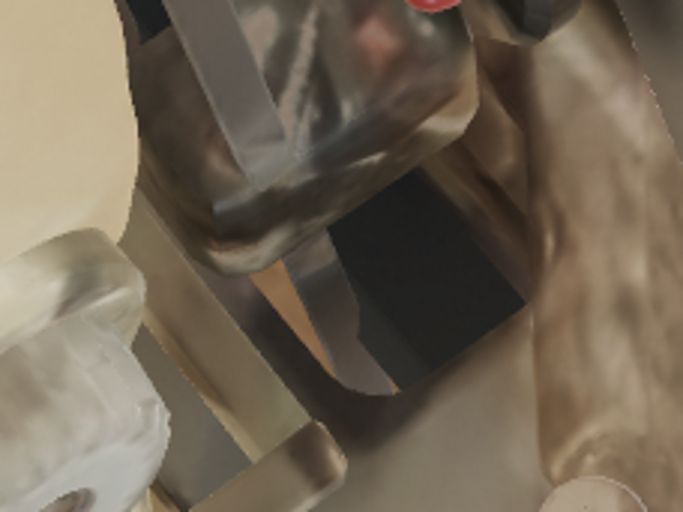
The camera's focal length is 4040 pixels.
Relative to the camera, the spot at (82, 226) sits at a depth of 50.7 cm.
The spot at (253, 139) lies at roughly 60.0 cm from the camera.
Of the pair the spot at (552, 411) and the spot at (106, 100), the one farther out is the spot at (552, 411).
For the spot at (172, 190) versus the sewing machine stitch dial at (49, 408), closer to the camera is the sewing machine stitch dial at (49, 408).
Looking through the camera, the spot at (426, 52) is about 63.0 cm away.
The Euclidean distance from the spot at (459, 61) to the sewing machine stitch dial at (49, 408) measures 15.6 cm.
